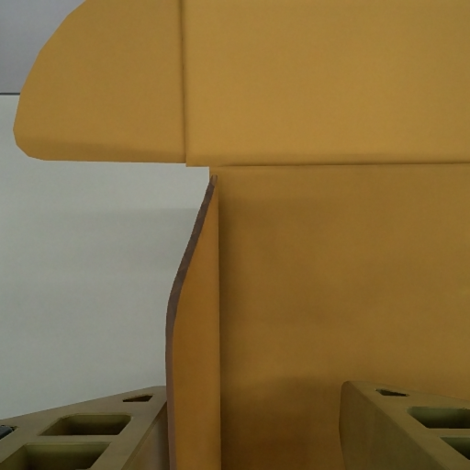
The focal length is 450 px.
Tell me how far the end effector's fingertips are from the point at [105, 113].
a. 195 mm
b. 68 mm
c. 115 mm
d. 330 mm
b. 68 mm
Tell me how far the end effector's fingertips are from the point at [123, 23].
a. 50 mm
b. 82 mm
b. 82 mm
Tell me how far the end effector's fingertips are from the point at [261, 285].
a. 27 mm
b. 47 mm
a. 27 mm
